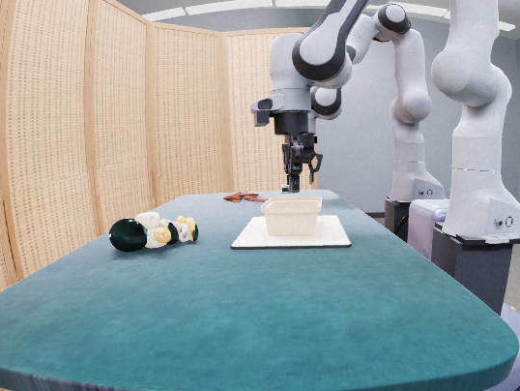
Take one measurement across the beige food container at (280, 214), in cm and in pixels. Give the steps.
Real span: about 10.2 cm
Edge pixels: (265, 216), (317, 216)
Span in the image = 317 - 265 = 52 px
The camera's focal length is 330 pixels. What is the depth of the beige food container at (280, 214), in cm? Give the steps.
Depth = focal length * real span / span in the image = 330 * 10.2 / 52 = 64.7 cm
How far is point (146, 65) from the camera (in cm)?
149.5
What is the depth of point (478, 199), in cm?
59.6
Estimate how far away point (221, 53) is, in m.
1.813
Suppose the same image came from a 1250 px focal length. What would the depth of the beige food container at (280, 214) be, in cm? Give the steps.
Depth = focal length * real span / span in the image = 1250 * 10.2 / 52 = 245.2 cm
